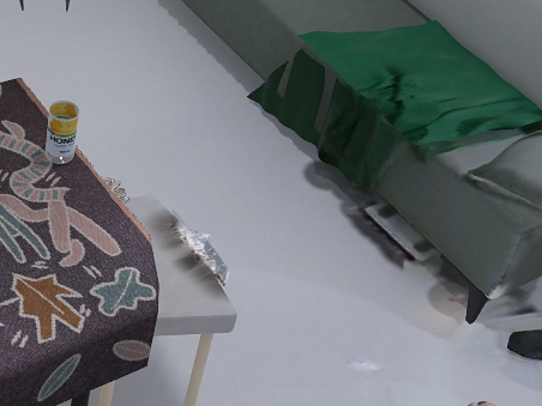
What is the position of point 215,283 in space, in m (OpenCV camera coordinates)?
(-0.124, 0.178, 2.655)

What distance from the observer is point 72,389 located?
219.3 centimetres

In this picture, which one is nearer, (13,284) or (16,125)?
(13,284)

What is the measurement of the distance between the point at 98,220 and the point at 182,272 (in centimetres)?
37.9

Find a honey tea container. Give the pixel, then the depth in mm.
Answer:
(55, 151), 2394 mm

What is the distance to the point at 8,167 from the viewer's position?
238.2 cm

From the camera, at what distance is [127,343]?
2.207 m

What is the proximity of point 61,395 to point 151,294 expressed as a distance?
0.246m

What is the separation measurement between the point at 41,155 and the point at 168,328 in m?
0.469

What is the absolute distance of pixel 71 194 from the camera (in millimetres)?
2364

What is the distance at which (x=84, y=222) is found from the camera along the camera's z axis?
231.6 centimetres

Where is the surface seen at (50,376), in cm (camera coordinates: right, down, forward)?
(-38.9, 30.8, 211.6)

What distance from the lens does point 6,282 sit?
216.8cm

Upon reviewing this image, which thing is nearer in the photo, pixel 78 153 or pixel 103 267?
pixel 103 267

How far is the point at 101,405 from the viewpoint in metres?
2.798

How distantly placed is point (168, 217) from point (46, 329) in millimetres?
714

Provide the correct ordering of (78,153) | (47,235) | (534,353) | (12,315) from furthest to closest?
1. (534,353)
2. (78,153)
3. (47,235)
4. (12,315)

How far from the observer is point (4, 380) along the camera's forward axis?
2031 mm
